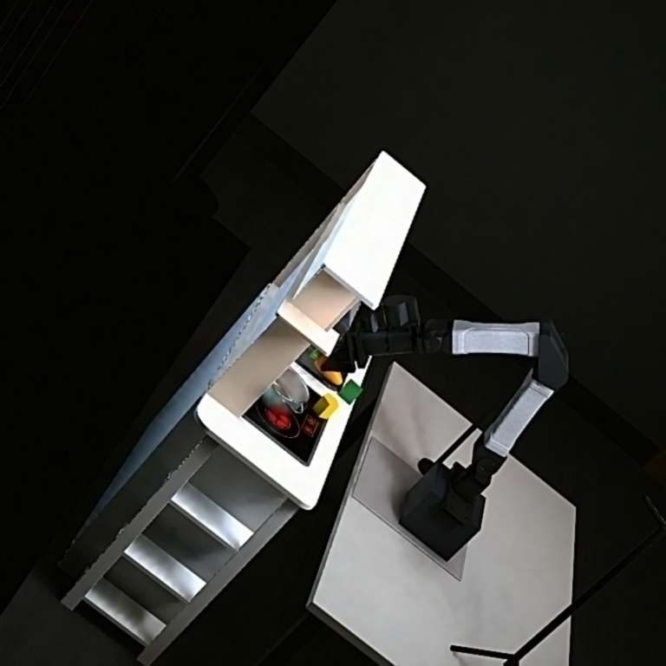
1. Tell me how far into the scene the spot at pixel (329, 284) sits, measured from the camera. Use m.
around 2.59 meters
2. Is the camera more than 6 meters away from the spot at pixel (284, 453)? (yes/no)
no
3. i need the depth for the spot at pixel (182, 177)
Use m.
around 4.68 meters
